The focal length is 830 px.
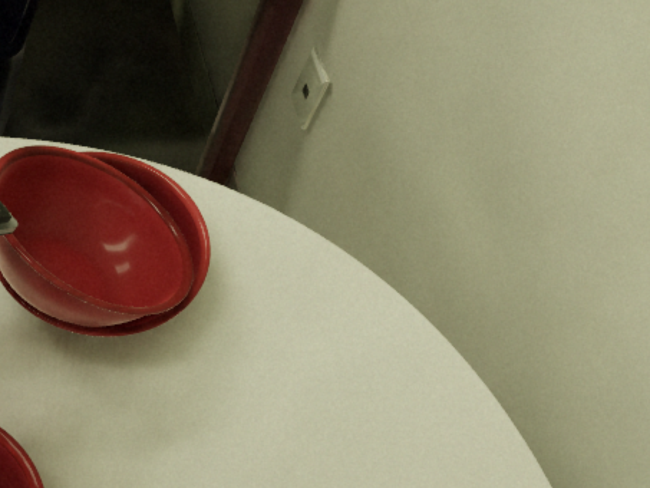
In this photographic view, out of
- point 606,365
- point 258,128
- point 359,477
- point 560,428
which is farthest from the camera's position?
point 258,128

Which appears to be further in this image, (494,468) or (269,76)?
(269,76)

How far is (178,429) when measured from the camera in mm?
638

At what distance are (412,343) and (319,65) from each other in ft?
1.971

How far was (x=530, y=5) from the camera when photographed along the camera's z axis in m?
0.828

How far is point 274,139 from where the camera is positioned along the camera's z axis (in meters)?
1.442

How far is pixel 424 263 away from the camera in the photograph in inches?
40.81

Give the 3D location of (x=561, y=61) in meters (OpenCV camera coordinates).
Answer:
(0.228, -0.176, 0.792)

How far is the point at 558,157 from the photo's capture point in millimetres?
805

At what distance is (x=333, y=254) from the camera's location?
777 mm

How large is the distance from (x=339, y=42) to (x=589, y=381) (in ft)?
2.091

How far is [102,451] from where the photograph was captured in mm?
610

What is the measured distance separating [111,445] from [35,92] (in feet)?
4.045

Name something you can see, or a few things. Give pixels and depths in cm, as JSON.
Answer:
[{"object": "red bowl", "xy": [88, 264], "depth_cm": 66.7}]

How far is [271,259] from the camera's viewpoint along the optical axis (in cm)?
75.0

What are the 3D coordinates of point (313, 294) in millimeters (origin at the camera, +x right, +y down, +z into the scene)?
(-10, 46, 746)

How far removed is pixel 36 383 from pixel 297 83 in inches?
31.22

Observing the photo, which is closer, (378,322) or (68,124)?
(378,322)
